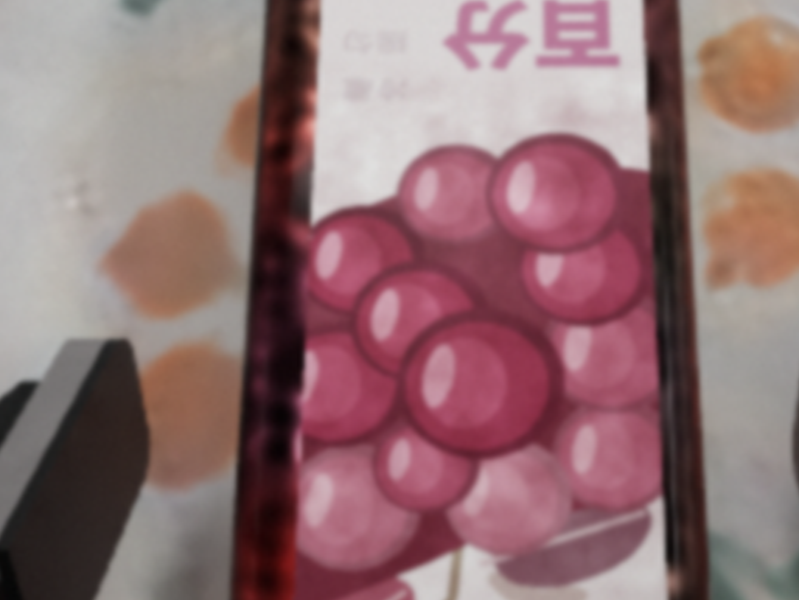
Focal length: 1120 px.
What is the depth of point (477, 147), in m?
0.14
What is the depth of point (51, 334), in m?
0.19
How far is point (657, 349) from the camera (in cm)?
13.0
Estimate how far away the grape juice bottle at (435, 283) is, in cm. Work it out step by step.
Real span ≈ 5.3 cm
Endpoints: (249, 273), (696, 297)
Span in the image = √((696 - 249)² + (297 - 273)²) = 448 px
Depth = focal length · real span / span in the image = 1120 · 5.3 / 448 = 13.2 cm
